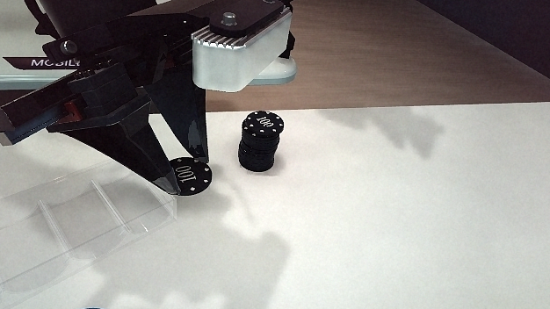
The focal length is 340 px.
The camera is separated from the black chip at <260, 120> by 34.3 cm.
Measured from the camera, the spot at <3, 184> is 30.0 cm away.
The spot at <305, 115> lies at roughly 45.8 cm from the camera.
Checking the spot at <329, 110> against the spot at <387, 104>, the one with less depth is the spot at <329, 110>.
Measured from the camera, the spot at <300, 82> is 212.5 cm away.
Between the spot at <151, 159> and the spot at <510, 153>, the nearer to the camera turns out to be the spot at <151, 159>.
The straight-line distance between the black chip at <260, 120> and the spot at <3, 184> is 23.5 cm.
